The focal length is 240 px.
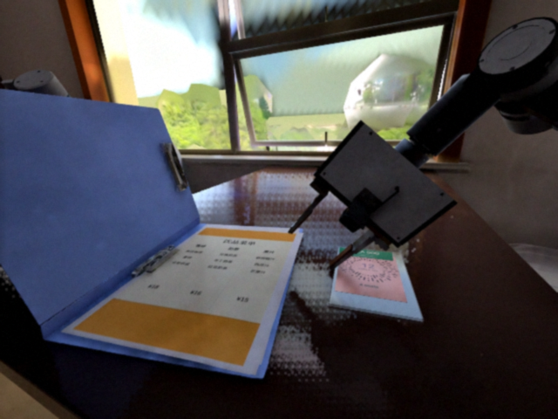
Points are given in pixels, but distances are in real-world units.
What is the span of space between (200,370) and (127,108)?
411 millimetres

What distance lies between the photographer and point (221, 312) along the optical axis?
0.899ft

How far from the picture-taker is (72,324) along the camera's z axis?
0.869 ft

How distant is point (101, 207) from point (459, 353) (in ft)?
1.464

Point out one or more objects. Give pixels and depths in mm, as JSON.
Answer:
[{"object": "menu folder", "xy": [84, 174], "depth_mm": 310}]

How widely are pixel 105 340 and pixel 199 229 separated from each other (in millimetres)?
287

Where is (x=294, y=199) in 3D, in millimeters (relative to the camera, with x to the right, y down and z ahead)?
(46, -30, 716)

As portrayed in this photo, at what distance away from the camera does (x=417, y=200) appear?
273 millimetres

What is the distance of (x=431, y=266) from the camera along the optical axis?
357mm

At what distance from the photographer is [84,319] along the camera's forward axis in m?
0.272

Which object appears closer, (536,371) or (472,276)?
(536,371)

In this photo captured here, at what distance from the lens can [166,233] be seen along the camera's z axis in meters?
0.433

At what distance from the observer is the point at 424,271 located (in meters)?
0.345

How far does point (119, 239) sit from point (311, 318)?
28.8 centimetres

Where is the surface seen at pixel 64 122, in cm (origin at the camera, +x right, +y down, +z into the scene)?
(-27.1, -10.9, 29.8)

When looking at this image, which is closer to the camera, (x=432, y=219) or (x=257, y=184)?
(x=432, y=219)

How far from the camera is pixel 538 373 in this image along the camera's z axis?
0.202m

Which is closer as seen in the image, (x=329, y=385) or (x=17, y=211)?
(x=329, y=385)
